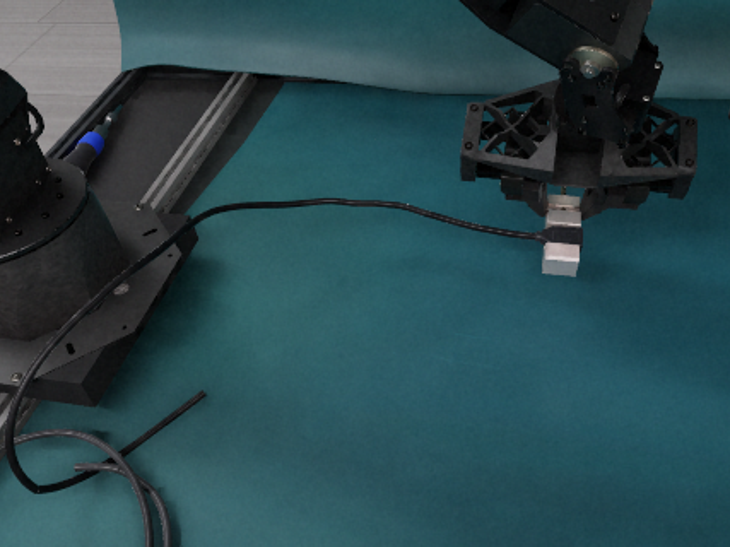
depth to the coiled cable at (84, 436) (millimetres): 538
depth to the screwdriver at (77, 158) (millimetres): 799
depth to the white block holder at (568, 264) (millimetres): 567
